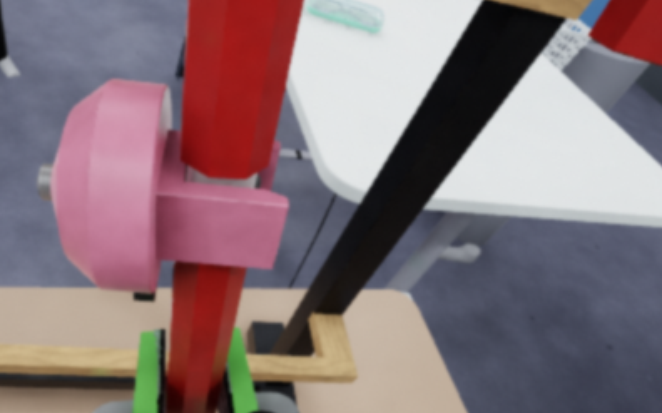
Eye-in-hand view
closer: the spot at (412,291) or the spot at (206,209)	spot at (206,209)
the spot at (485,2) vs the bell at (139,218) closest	bell at (139,218)
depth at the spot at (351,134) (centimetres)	71.7
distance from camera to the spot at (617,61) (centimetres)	176.3
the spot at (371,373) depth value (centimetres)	44.0
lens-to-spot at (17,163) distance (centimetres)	156.3
